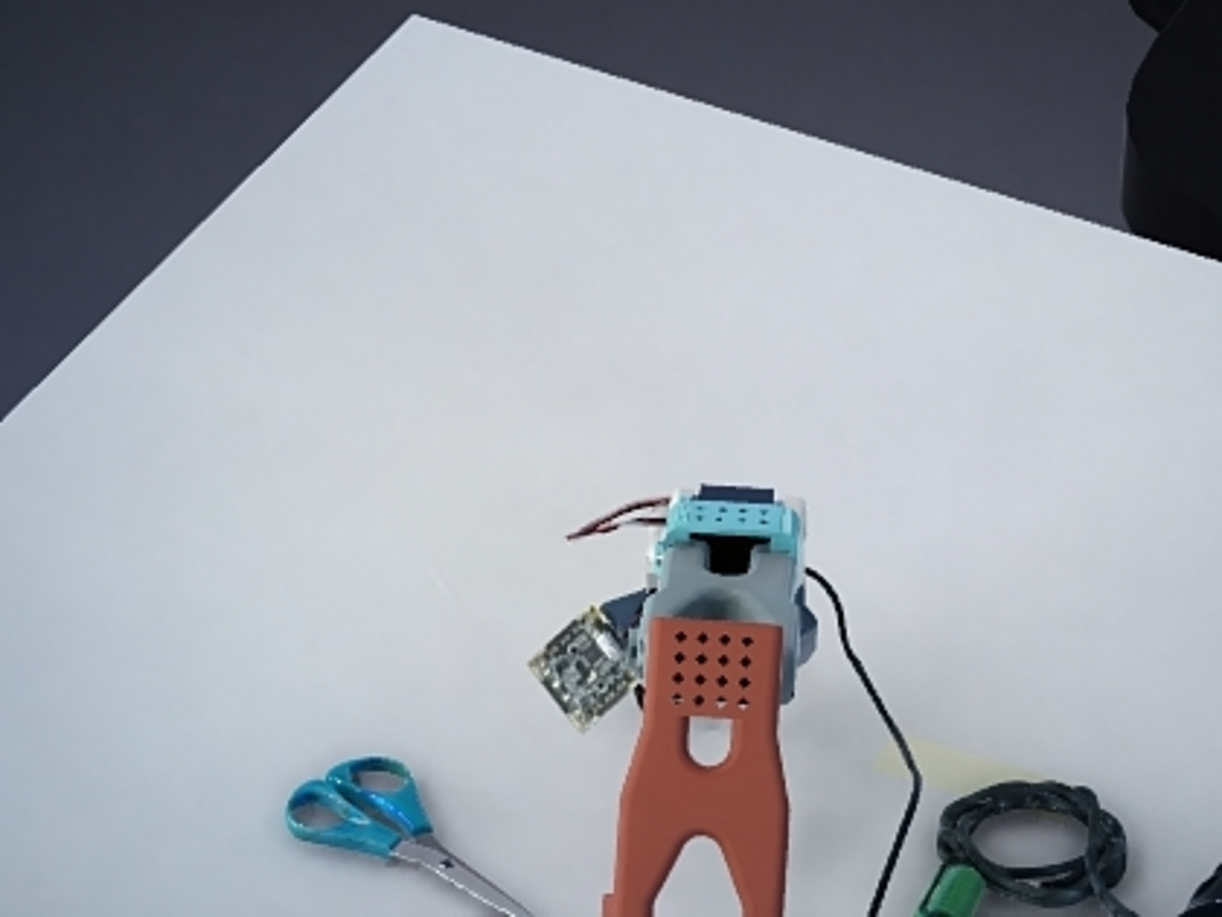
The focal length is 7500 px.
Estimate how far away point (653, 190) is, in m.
3.421
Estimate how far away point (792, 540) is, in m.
2.898
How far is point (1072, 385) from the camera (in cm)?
331.4
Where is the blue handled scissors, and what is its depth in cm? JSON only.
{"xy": [353, 831], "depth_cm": 302.0}
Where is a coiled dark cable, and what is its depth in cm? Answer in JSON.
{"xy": [1008, 880], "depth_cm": 301.4}
